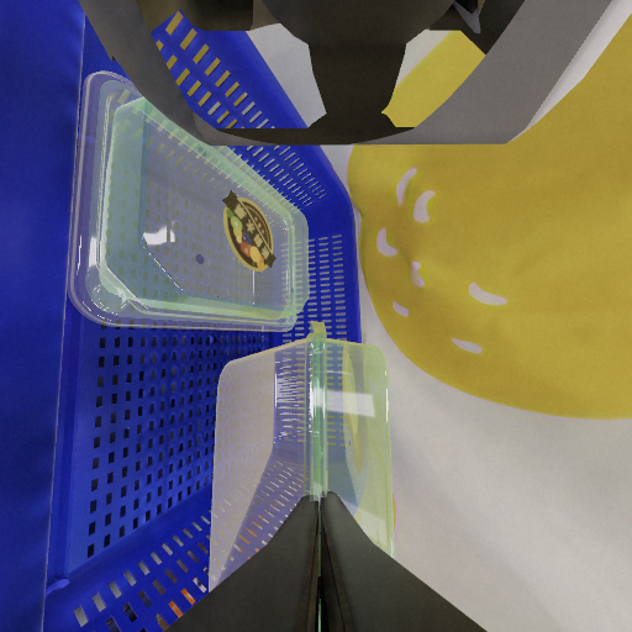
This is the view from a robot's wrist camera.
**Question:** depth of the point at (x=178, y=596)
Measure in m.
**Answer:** It's about 0.132 metres away.

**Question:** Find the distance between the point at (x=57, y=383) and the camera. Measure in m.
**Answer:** The depth is 0.059 metres.

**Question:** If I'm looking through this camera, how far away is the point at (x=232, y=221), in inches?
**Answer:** That's 5.8 inches.

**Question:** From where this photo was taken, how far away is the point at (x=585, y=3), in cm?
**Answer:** 1.0 centimetres or so.

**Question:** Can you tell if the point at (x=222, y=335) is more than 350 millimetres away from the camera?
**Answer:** no

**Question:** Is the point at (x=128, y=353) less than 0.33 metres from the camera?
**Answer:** yes

